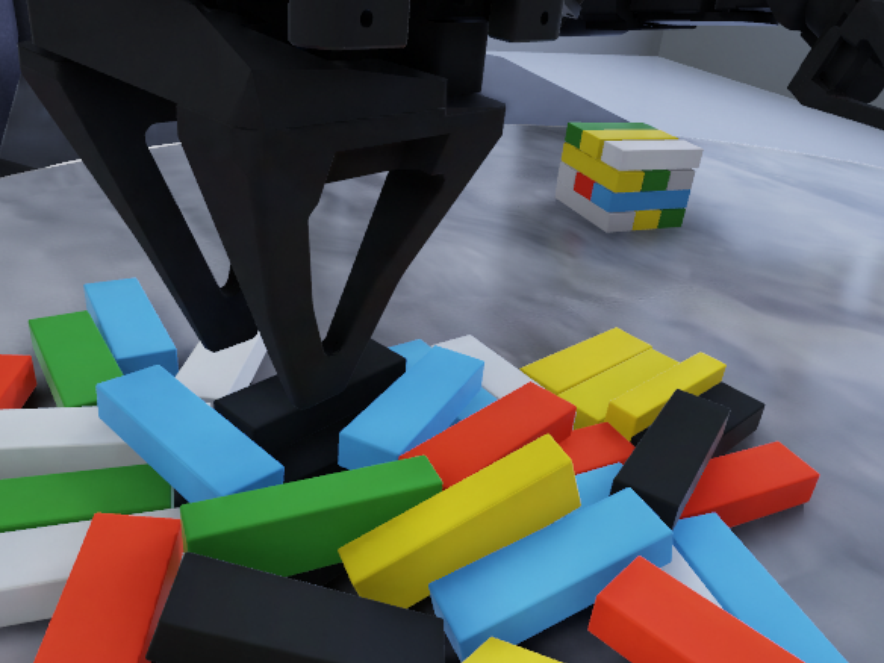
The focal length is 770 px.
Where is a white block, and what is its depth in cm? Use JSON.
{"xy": [642, 152], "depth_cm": 37.3}
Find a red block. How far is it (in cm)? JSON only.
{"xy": [645, 621], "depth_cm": 14.6}
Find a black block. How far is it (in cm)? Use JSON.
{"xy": [336, 659], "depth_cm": 13.5}
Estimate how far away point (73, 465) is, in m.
0.185
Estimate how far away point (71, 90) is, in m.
0.149
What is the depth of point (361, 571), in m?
0.152
